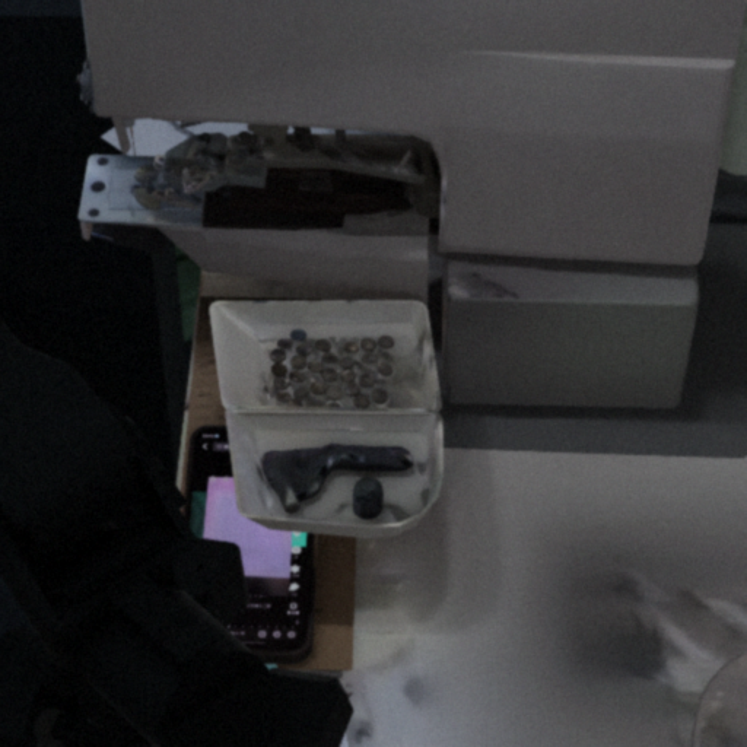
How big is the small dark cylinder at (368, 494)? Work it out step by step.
Real size ≈ 2.4 cm
Edges: (368, 477), (368, 519)
Size in pixels = 519 - 477 = 42 px
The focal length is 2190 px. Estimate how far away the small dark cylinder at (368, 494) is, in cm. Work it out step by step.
Depth = focal length × real size / size in pixels = 2190 × 2.4 / 42 = 125.1 cm
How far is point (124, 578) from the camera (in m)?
0.93
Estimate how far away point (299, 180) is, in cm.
136.2
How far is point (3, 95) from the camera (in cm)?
171.3
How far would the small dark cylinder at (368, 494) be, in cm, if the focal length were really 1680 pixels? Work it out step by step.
Depth = focal length × real size / size in pixels = 1680 × 2.4 / 42 = 96.0 cm
